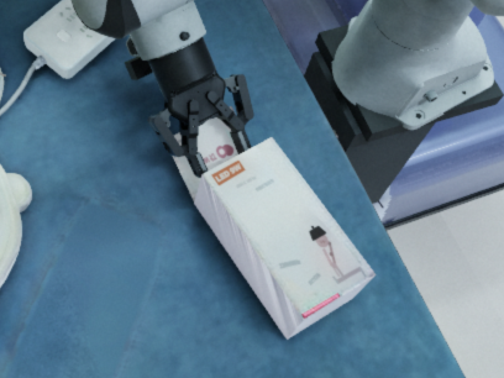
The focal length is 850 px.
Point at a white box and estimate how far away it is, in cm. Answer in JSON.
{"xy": [326, 274], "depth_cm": 95.8}
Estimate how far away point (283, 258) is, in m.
0.965
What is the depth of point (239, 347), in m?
1.003
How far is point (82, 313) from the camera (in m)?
1.018
